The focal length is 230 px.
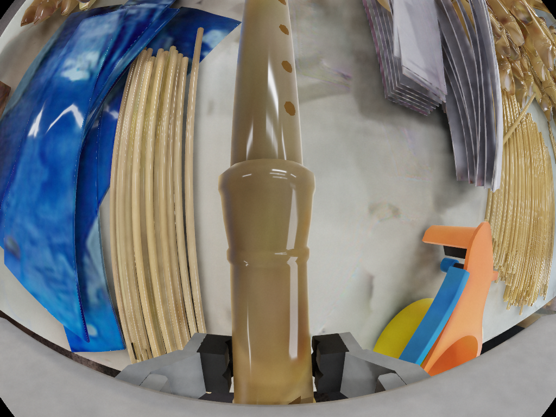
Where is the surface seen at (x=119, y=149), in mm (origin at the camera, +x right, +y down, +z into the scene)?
(-123, -46, 147)

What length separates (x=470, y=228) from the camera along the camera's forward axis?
4.85 inches

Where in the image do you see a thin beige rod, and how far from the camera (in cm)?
[137,223], 14.1 cm

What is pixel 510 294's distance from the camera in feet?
0.573

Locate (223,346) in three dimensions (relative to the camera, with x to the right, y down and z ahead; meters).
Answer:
(-0.018, 0.047, 0.067)

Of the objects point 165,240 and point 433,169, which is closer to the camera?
point 165,240

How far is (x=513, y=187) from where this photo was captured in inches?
7.22

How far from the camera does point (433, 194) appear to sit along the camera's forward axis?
0.582ft

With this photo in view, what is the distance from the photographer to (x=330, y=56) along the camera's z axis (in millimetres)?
177

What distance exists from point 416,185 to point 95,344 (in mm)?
313

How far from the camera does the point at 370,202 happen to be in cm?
17.0

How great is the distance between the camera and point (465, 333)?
112mm

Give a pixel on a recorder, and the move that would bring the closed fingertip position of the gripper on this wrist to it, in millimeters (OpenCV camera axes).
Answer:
[267, 78], offset (-1, -96, -17)

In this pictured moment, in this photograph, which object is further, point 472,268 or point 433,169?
point 433,169

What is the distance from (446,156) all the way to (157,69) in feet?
0.904

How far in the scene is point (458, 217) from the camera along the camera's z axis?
18.0 centimetres

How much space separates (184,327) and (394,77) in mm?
262

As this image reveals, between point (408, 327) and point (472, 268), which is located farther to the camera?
point (408, 327)

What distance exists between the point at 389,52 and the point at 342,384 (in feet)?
0.778
